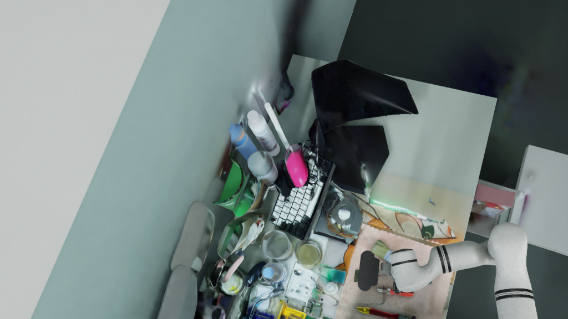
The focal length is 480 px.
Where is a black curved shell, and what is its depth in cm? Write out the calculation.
Location: (349, 89)
Edges: (314, 100), (404, 81)
Span in the image = sqrt((404 - 314)^2 + (100 - 81)^2) = 92 px
Actual span ≈ 29.0 cm
Distance from the camera = focal length * actual span / span in the image = 480 * 29.0 / 92 = 151.3 cm
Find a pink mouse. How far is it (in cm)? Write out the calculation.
Location: (292, 175)
Edges: (286, 149), (306, 186)
Span in the image = sqrt((306 - 286)^2 + (186 - 149)^2) = 42 px
Actual span ≈ 13.0 cm
Distance from the camera = focal length * actual span / span in the image = 480 * 13.0 / 42 = 148.6 cm
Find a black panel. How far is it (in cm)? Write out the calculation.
Location: (370, 147)
Edges: (356, 125), (356, 193)
Span in the image = 193 - 125 = 68 px
Actual span ≈ 23.2 cm
Distance from the camera = focal length * actual span / span in the image = 480 * 23.2 / 68 = 163.8 cm
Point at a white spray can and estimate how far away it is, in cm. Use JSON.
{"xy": [267, 142], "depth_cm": 152.2}
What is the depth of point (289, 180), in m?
1.519
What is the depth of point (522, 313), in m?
0.922
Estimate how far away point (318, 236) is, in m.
1.548
